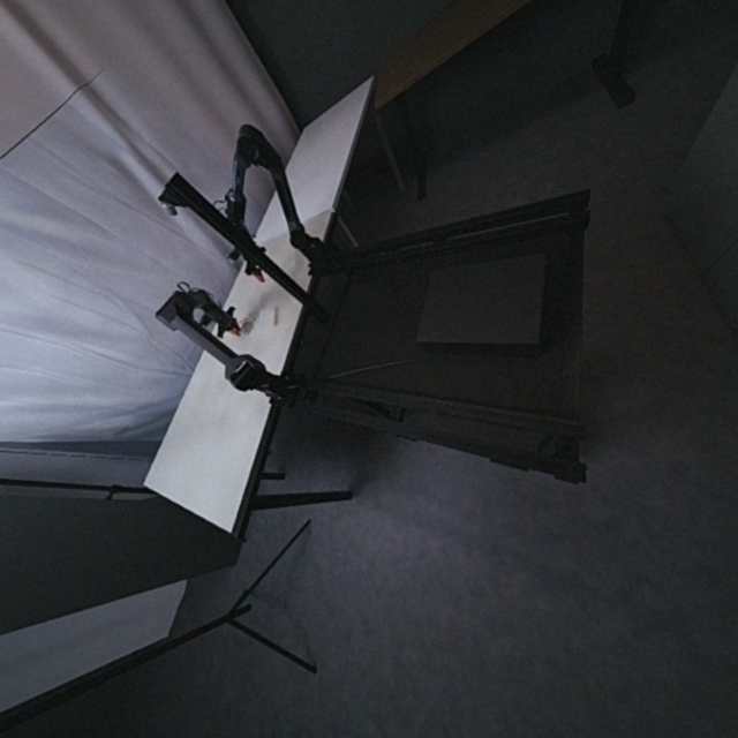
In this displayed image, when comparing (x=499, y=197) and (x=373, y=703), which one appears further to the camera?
(x=499, y=197)

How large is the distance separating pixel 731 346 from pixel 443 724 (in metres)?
1.752

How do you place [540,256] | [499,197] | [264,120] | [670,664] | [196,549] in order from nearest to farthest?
[540,256] → [670,664] → [196,549] → [499,197] → [264,120]

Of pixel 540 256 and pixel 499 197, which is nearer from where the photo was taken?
pixel 540 256

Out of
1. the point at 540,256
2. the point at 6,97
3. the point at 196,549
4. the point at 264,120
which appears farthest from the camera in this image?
the point at 264,120

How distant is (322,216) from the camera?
48.49 inches

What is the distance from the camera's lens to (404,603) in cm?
104.5

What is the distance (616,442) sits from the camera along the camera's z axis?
92.0 cm

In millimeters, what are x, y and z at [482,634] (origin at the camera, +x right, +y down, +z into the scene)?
(433, 1014, 894)

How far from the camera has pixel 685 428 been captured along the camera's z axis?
849 millimetres

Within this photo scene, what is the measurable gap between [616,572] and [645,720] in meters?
0.345

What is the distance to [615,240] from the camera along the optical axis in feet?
3.942

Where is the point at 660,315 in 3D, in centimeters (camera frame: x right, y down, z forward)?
(124.7, -23.0, 100.4)

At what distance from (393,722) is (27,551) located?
1550mm

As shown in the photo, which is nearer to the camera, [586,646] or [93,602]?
[586,646]

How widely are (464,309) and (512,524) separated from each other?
95.9 centimetres

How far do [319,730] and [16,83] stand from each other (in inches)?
112.71

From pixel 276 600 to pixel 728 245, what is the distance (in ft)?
8.443

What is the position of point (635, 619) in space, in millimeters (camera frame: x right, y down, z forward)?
(850, 799, 747)

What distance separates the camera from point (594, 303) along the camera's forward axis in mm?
1137

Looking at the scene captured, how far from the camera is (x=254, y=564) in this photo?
1485 millimetres

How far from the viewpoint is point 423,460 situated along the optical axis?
1.237 meters

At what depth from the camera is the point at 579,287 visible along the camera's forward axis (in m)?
0.533
